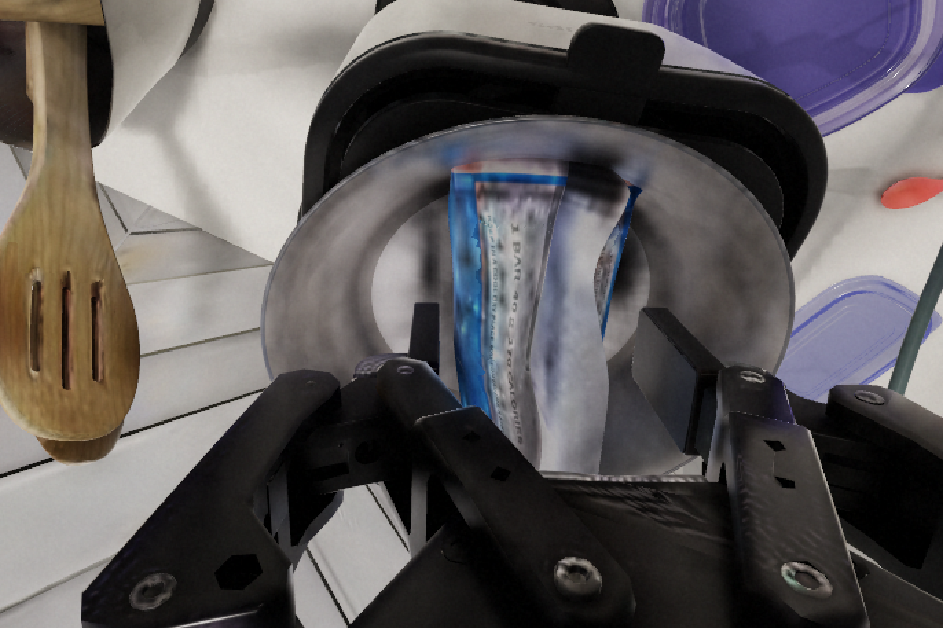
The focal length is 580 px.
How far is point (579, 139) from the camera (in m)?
0.123
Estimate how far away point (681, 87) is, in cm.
13.8
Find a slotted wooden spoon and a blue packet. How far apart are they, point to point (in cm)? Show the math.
Slotted wooden spoon: at (62, 204), depth ≈ 24.1 cm
Blue packet: at (556, 385), depth ≈ 14.2 cm
Offset across the image ≈ 18.7 cm
Depth offset = 24.1 - 14.2 = 9.9 cm
Distance = √(offset across the image² + depth offset²) = √(18.7² + 9.9²) = 21.2 cm
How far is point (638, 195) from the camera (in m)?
0.148
